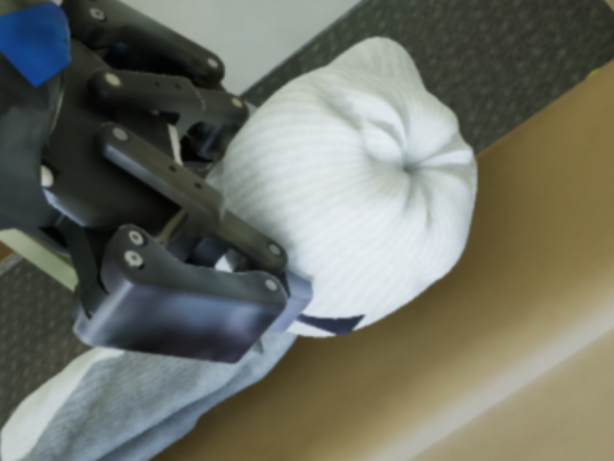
What margin of depth does the spot at [436, 283] have over the spot at [40, 171]? A rough figure will do. Tell me briefly.
About 0.10 metres further away.
What's the distance between the spot at [560, 245] and the spot at [313, 227]? A rough figure will do. Answer in a sentence.
They're about 0.09 metres apart.
How much larger is the depth of the spot at [79, 350] than that of the spot at [280, 181]? A rough figure will do. Tell me briefly.
About 1.56 metres.
Can you estimate how far the spot at [590, 406] is from the spot at [40, 171]? A rough figure will do. Tell me briefly.
Best guess: 0.20 metres.
How far into the scene is the spot at [590, 406], counting from the camera? A rough figure will do. Tell me briefly.
Approximately 0.49 metres.
For this image, is the spot at [313, 227] less than 0.3 metres away from the camera? Return a boolean.
False
